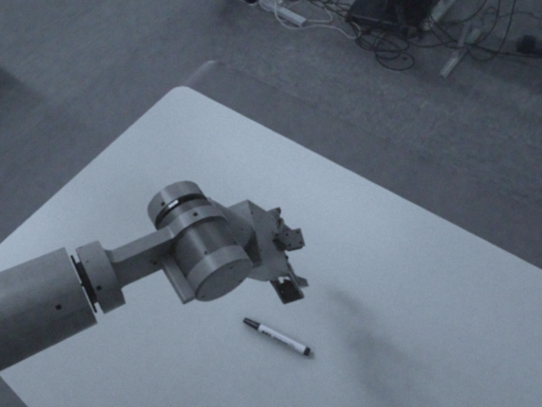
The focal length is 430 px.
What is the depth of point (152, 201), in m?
0.41
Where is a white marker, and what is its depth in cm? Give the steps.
Pixel: (275, 334)
Opposite edges: (249, 323), (309, 352)
Apparent size = sqrt((309 - 249)^2 + (352 - 323)^2) = 67 px
Real size ≈ 12.0 cm
Depth = focal length * real size / apparent size = 430 * 12.0 / 67 = 77.0 cm
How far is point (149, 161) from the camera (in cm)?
104.5
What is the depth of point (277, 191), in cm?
96.8
